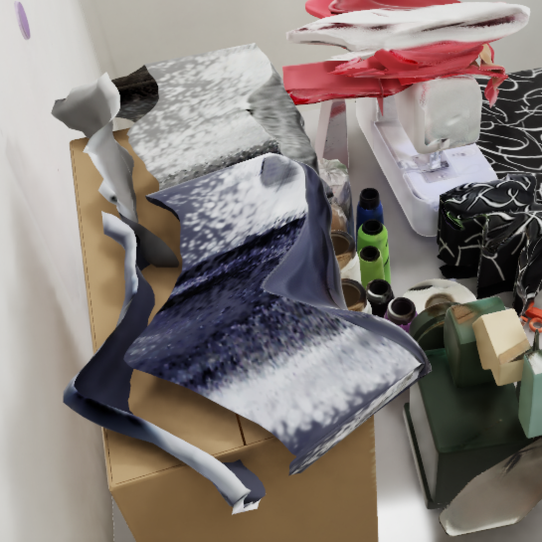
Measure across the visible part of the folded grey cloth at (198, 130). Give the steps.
True size ≈ 20.5 cm
Edge pixels: (100, 193), (282, 77)
Size in pixels = √((282 − 100)² + (193 − 77)²) = 216 px
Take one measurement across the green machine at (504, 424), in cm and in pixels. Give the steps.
True size ≈ 21.2 cm
Edge pixels: (474, 300), (526, 515)
Size in pixels = √((526 − 474)² + (515 − 300)²) = 221 px
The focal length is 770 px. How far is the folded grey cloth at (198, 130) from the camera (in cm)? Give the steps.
Distance = focal length × true size ÷ size in pixels = 770 × 20.5 ÷ 216 = 73.1 cm
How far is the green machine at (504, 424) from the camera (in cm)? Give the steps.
Distance = focal length × true size ÷ size in pixels = 770 × 21.2 ÷ 221 = 73.9 cm
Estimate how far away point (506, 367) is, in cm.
68.8
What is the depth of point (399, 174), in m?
1.134
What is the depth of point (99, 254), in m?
0.661
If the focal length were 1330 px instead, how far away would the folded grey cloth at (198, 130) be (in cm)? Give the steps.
Distance = focal length × true size ÷ size in pixels = 1330 × 20.5 ÷ 216 = 126.2 cm
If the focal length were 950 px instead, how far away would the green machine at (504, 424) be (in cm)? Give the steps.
Distance = focal length × true size ÷ size in pixels = 950 × 21.2 ÷ 221 = 91.1 cm
